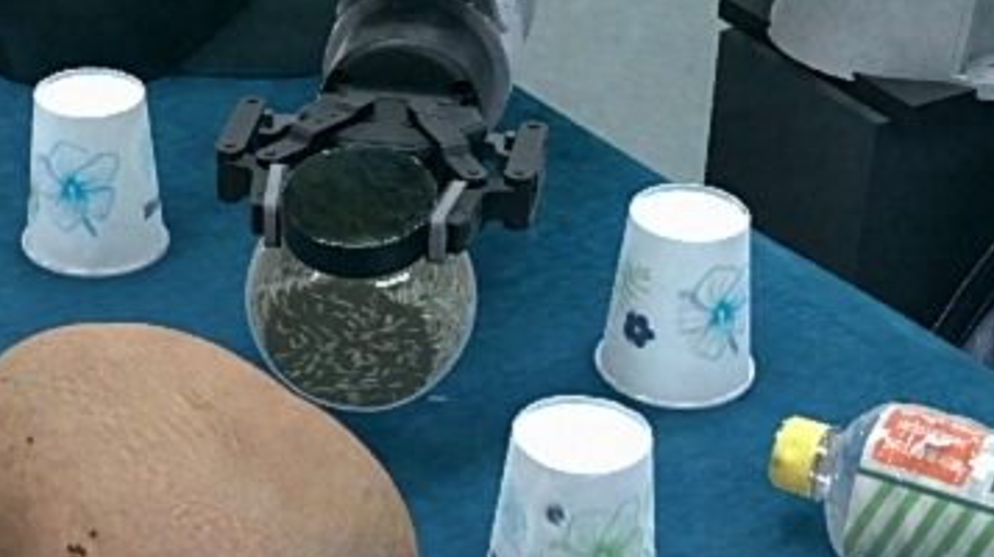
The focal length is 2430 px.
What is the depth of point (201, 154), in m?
1.285
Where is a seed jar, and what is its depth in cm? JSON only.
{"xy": [377, 341], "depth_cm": 99.9}
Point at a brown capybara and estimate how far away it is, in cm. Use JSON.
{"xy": [215, 491], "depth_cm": 82.0}
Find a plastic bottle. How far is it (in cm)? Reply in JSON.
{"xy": [939, 497], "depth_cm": 93.9}
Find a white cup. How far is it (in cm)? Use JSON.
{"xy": [588, 522], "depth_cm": 90.5}
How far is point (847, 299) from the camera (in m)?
1.169
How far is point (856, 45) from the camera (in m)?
1.353
